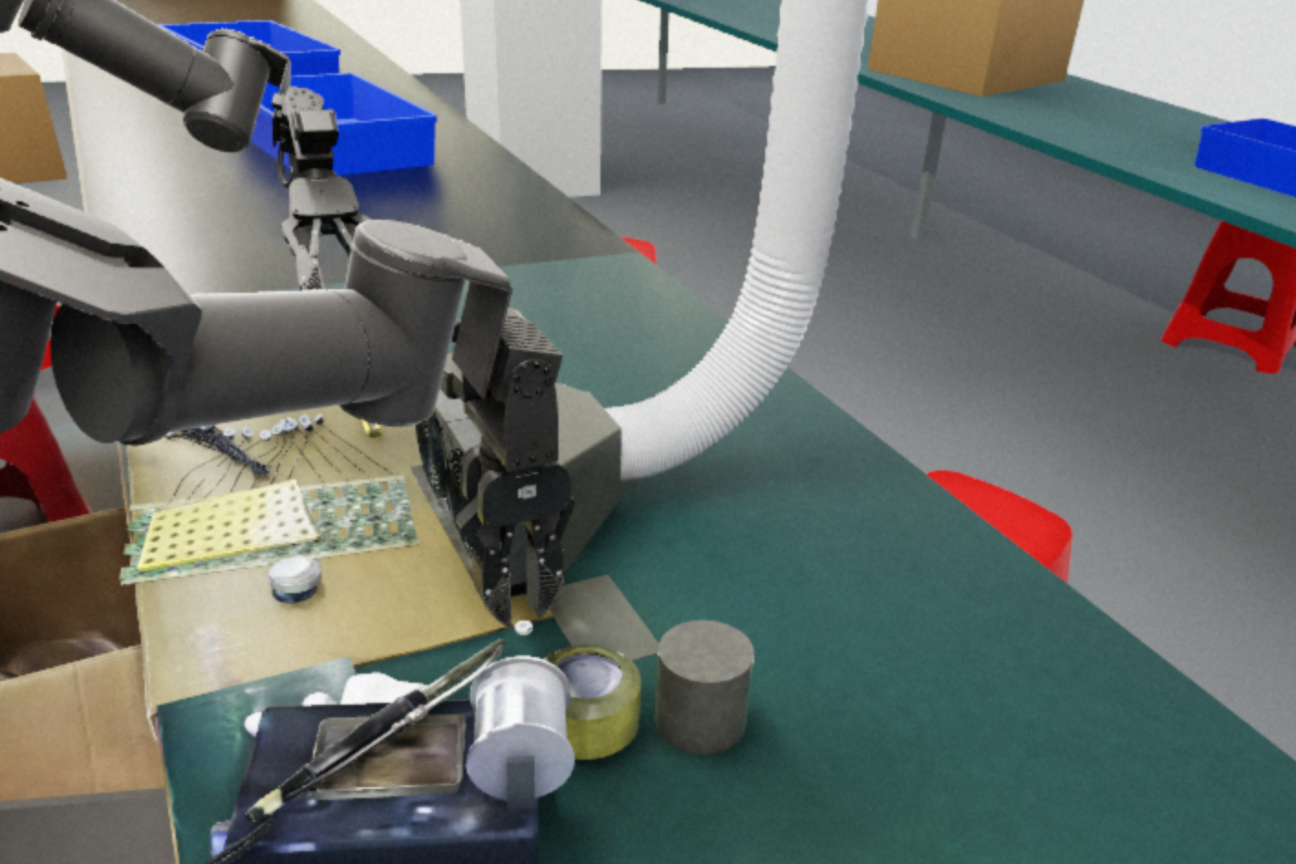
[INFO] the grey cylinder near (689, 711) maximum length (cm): 11
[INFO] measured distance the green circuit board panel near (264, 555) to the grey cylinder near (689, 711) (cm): 49
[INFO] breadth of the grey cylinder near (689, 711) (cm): 8
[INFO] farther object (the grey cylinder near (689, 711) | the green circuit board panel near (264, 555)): green circuit board panel
